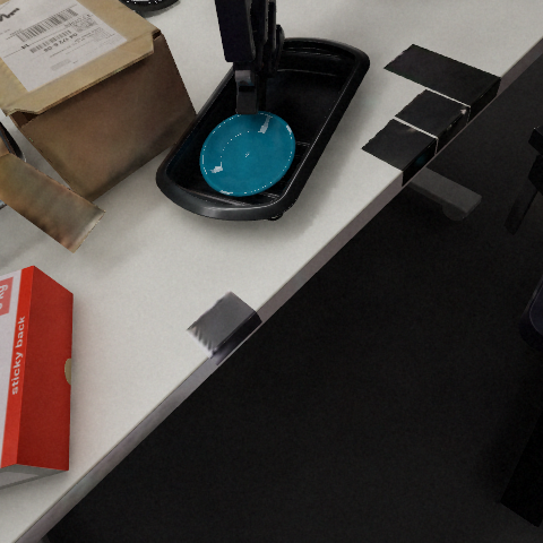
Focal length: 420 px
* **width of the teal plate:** 4 inches.
